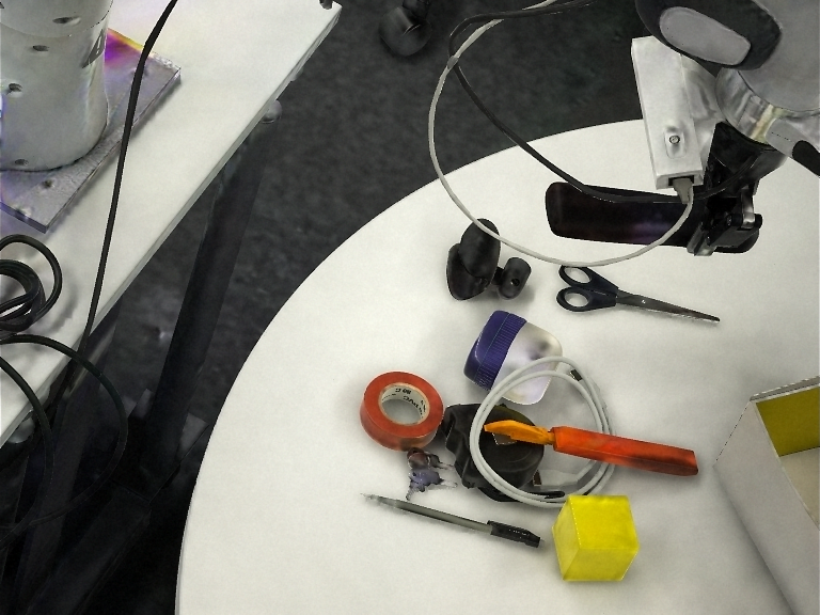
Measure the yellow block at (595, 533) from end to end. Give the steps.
Actual span ~ 6.8 cm
Edges: (595, 495), (595, 580)
Apparent span = 580 - 495 = 85 px
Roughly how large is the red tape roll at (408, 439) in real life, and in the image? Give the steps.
Actual span ~ 6.5 cm
Edges: (363, 396), (438, 426)
Apparent span = sqrt((438 - 363)**2 + (426 - 396)**2) = 81 px
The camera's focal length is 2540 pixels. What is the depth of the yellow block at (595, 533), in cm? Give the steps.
Depth = focal length * actual span / apparent span = 2540 * 6.8 / 85 = 203.2 cm
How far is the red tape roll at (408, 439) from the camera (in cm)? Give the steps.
Depth = focal length * actual span / apparent span = 2540 * 6.5 / 81 = 203.8 cm
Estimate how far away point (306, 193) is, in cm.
313.2
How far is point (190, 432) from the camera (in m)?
2.78
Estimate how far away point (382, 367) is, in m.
2.08
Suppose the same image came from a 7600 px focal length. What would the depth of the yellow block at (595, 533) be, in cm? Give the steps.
Depth = focal length * actual span / apparent span = 7600 * 6.8 / 85 = 608.0 cm
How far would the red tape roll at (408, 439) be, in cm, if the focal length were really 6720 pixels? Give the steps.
Depth = focal length * actual span / apparent span = 6720 * 6.5 / 81 = 539.3 cm
